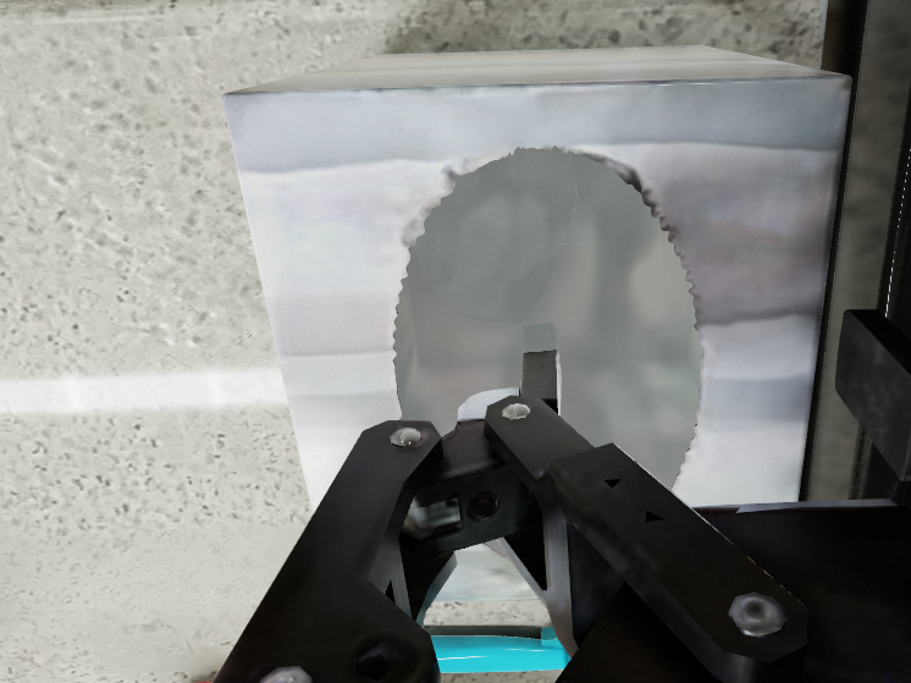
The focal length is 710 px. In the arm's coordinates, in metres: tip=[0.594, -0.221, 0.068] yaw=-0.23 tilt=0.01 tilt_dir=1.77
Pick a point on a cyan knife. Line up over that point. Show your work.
Cyan knife: pixel (484, 657)
Going straight down, the gripper lands at: (640, 226)
Offset right in the image ~ -0.076 m
Offset up in the image ~ -0.207 m
Image right, in the arm's axes = (cos(yaw), sin(yaw)) = (cos(-0.23), sin(-0.23)) = (0.974, -0.228)
Image up, in the arm's axes = (-sin(yaw), cos(yaw)) = (0.228, 0.974)
Move = offset right * image right + offset up * image up = -0.076 * (0.974, -0.228) + (-0.207) * (0.228, 0.974) = (-0.121, -0.184) m
New position = tip + move = (0.594, -0.221) + (-0.121, -0.184) = (0.473, -0.405) m
Length of the move = sqrt((-0.121)**2 + (-0.184)**2) = 0.220 m
Lined up already (within 0.02 m)? 0.220 >= 0.02, so no
